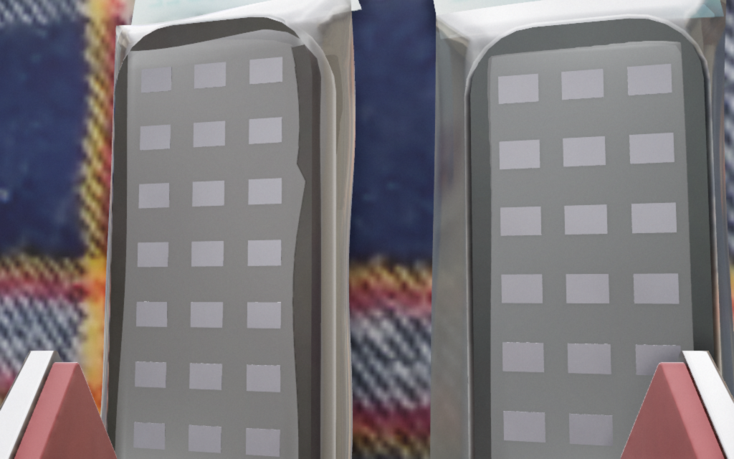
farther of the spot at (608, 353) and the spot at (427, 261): the spot at (427, 261)
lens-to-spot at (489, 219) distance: 5.2 in
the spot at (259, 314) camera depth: 5.6 in
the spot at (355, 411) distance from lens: 6.3 in
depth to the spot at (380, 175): 6.4 in
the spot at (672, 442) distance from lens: 3.5 in
